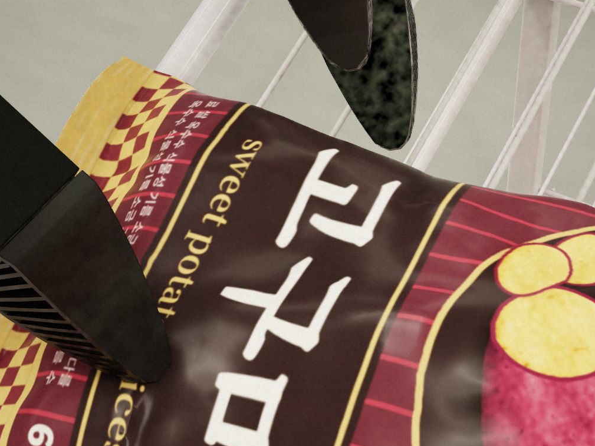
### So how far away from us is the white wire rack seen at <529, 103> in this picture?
933 millimeters

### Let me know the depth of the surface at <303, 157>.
500 millimeters

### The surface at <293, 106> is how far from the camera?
1708 millimeters

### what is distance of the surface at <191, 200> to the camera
494 millimeters

